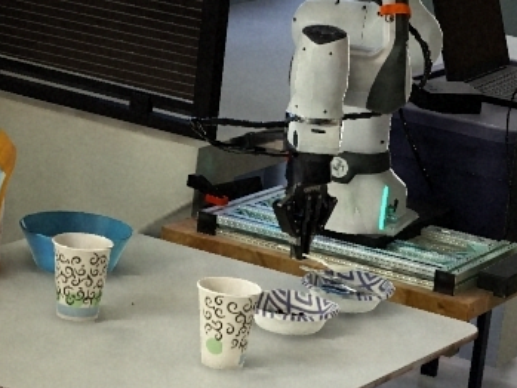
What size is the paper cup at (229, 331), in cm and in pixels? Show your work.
True size: about 13.5 cm
Opposite edges: (229, 277), (229, 369)
Apparent size = 369 - 277 = 92 px
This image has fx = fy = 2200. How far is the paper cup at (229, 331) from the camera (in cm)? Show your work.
Distance = focal length * true size / apparent size = 2200 * 13.5 / 92 = 322.8 cm
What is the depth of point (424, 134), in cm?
395.7
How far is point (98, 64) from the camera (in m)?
4.16
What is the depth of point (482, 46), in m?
4.31
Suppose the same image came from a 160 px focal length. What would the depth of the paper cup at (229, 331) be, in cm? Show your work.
Distance = focal length * true size / apparent size = 160 * 13.5 / 92 = 23.5 cm
